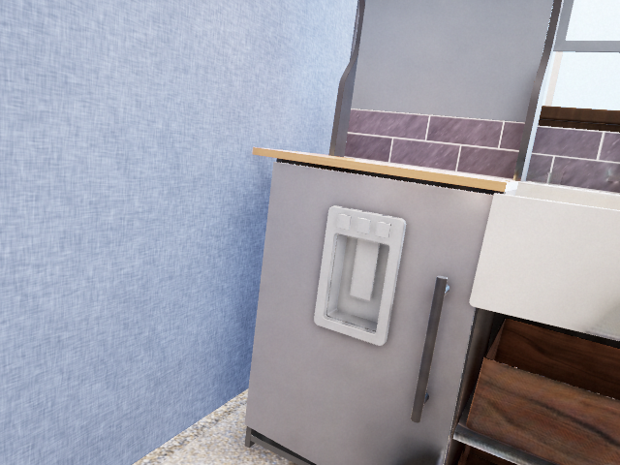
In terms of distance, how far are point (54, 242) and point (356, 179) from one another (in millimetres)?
393

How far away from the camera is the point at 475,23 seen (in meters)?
0.78

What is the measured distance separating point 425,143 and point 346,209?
0.901ft

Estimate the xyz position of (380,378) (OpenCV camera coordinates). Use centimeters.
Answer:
(10.3, 21.4, 67.1)

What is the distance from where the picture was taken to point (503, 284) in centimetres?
57.2

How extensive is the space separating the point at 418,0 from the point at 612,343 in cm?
67.8

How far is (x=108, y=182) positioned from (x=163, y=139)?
101 mm

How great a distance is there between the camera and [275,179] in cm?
72.5

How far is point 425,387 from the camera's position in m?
0.60

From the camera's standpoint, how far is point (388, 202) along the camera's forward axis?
0.64 meters

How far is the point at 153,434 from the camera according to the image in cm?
72.8

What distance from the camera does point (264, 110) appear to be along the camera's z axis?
813mm

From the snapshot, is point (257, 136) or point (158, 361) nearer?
point (158, 361)

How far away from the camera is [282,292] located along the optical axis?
74.0 centimetres

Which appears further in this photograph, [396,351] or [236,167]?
[236,167]

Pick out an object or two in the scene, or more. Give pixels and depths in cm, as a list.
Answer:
- fridge door [407,247]: 63.1 cm

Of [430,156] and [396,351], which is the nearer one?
[396,351]

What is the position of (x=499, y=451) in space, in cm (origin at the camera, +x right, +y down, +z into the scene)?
(25.1, 29.1, 60.5)
